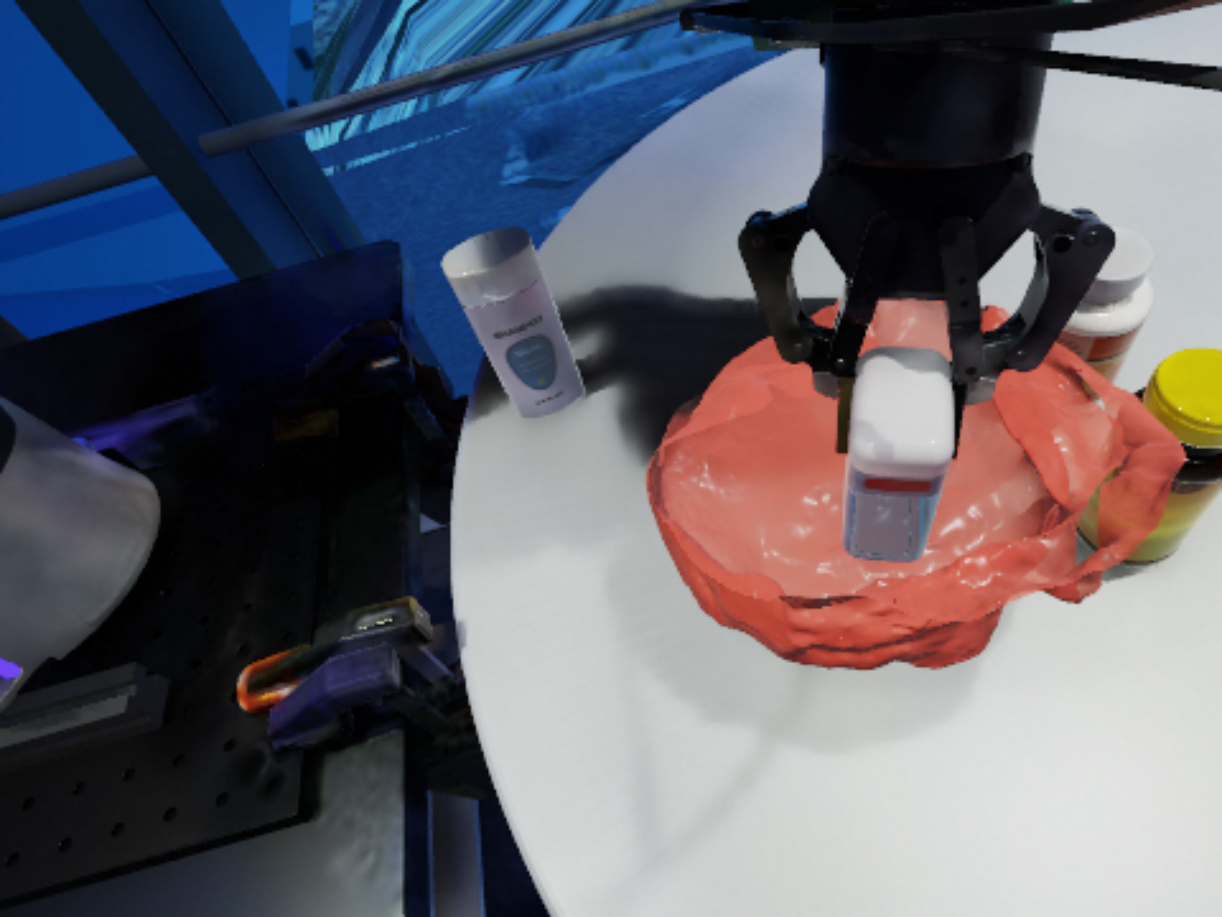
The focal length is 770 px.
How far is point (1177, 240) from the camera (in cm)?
48.8
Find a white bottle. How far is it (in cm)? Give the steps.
Pixel: (520, 350)
Endpoints: (492, 366), (565, 336)
Apparent span = √((565 − 492)² + (366 − 336)²) = 79 px
True span ≈ 4.5 cm
Distance = focal length × true span / apparent span = 770 × 4.5 / 79 = 43.9 cm
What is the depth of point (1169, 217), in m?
0.501
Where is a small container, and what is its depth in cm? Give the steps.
Pixel: (910, 429)
Endpoints: (847, 450), (951, 459)
Apparent span = √((951 − 847)² + (459 − 450)²) = 104 px
True span ≈ 4.0 cm
Distance = focal length × true span / apparent span = 770 × 4.0 / 104 = 29.6 cm
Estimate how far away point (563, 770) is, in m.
0.352
